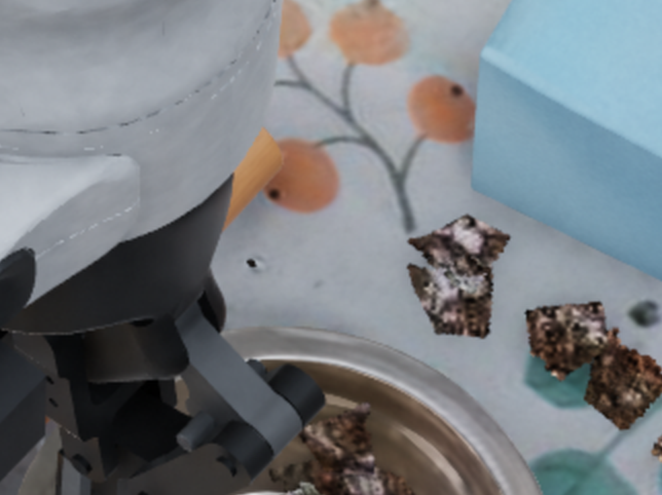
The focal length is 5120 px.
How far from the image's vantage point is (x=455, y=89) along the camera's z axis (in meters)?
1.351

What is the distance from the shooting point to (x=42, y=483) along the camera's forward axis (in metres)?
1.246

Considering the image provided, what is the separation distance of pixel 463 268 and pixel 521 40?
7.5cm

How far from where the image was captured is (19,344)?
1.048 metres

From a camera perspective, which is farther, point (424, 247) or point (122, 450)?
point (424, 247)

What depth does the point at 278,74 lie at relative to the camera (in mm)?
1350

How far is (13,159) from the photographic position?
0.934 metres

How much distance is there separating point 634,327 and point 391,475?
0.085 m

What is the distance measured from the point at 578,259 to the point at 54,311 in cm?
35.1

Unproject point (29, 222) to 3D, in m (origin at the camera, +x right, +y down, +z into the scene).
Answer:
(-0.055, -0.004, 0.933)

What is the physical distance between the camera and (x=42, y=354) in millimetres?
1043

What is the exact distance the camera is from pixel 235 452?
40.68 inches

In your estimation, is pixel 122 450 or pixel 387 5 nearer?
pixel 122 450

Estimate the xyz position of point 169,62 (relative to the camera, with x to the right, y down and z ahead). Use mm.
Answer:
(-29, -33, 921)

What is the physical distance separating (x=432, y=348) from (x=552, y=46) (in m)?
0.090

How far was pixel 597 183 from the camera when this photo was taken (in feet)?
4.263

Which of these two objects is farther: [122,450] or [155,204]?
[122,450]
